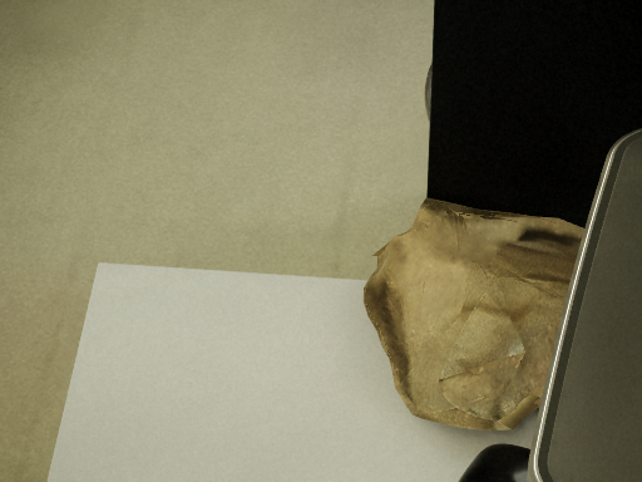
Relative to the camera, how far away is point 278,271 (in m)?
2.409

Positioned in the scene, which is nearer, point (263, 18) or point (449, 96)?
point (449, 96)

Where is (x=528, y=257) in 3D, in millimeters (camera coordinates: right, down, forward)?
(123, 10, 1217)

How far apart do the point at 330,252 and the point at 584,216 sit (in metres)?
1.200

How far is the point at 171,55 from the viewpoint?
266.5cm

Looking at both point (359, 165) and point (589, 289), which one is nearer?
point (589, 289)

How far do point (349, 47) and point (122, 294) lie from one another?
1.446 metres

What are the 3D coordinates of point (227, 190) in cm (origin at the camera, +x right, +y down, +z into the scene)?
(-11.3, -6.2, 250.0)

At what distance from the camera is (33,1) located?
2.741m

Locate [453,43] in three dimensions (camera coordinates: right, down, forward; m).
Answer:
(0.074, -0.110, 1.146)

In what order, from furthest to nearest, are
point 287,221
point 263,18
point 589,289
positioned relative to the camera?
point 263,18, point 287,221, point 589,289

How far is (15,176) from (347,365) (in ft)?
4.482

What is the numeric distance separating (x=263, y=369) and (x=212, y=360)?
0.103 ft

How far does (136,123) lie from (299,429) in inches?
56.34

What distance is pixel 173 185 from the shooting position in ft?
8.225

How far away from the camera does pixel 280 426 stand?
1192mm

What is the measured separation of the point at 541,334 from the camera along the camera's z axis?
1.178 meters

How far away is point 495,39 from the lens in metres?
1.141

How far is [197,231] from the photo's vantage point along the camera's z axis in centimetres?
245.4

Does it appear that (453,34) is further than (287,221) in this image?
No

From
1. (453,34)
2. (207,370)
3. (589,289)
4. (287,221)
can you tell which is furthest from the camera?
(287,221)

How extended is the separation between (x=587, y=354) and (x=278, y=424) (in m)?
0.455

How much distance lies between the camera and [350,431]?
3.900 ft
